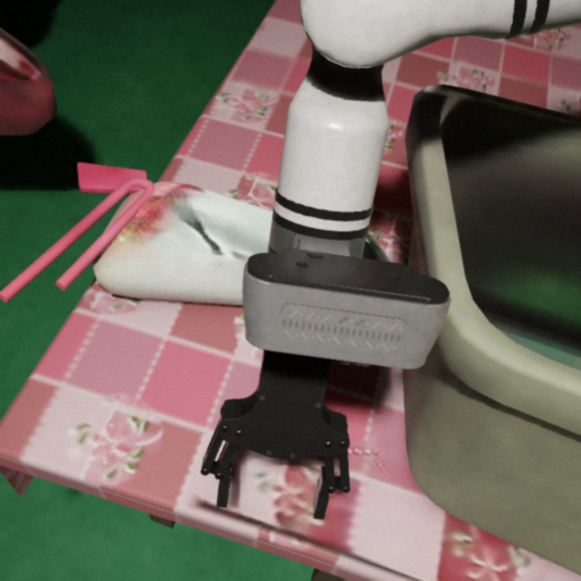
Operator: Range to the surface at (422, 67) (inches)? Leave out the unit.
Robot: 39.9
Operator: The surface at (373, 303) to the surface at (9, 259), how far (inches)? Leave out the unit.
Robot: 55.8
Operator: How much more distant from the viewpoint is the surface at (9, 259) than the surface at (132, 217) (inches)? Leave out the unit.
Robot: 33.2
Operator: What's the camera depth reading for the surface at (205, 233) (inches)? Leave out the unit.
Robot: 27.5
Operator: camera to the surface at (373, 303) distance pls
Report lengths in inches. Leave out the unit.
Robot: 12.2
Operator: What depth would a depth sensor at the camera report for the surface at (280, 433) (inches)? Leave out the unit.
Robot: 17.6
